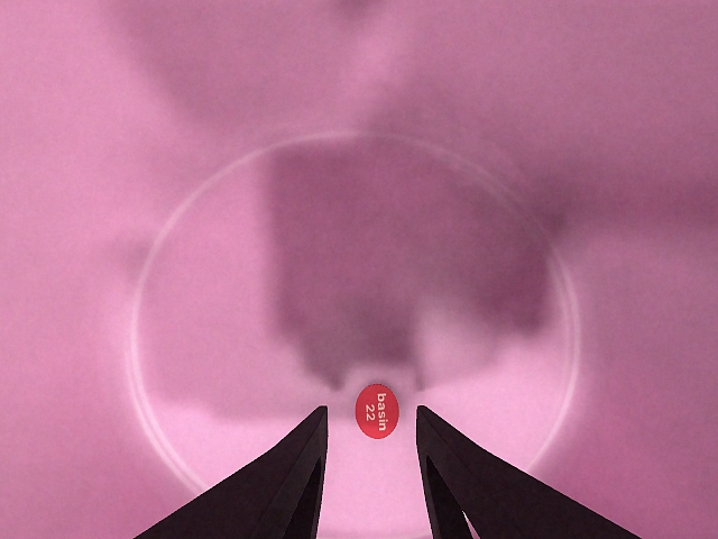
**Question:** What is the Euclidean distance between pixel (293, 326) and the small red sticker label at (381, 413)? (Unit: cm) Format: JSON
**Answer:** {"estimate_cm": 5.1}

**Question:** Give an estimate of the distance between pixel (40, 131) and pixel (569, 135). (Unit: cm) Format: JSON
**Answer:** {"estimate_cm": 12.6}

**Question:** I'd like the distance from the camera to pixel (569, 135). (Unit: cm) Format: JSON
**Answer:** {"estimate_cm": 6.8}

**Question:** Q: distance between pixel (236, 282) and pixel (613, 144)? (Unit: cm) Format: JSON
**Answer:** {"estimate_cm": 12.1}

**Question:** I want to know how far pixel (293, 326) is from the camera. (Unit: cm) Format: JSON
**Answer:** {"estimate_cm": 10.3}

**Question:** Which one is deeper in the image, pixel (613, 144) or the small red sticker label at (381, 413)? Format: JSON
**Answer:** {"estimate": "small red sticker label at (381, 413)"}

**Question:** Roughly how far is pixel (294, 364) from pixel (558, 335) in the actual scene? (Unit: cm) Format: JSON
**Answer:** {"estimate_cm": 10.5}

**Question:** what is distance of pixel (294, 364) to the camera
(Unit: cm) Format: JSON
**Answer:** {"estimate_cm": 10.5}

